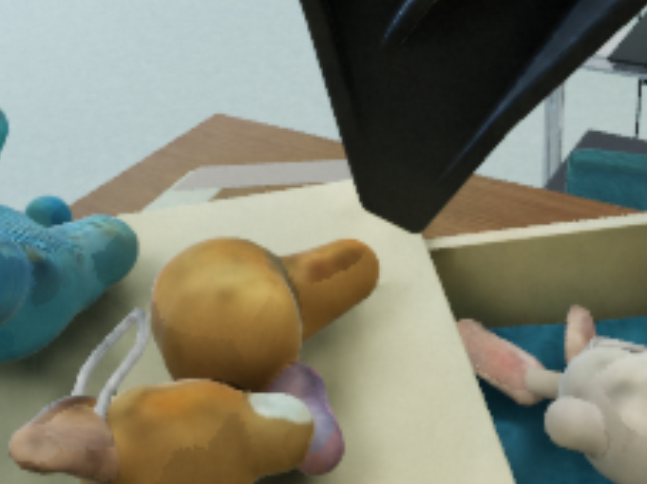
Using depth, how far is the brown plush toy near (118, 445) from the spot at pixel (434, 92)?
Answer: 7.8 centimeters
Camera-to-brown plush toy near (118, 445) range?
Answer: 14.6 centimeters
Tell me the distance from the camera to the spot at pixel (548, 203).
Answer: 41.4 centimeters
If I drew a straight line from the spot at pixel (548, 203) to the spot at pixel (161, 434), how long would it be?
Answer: 30.7 centimeters
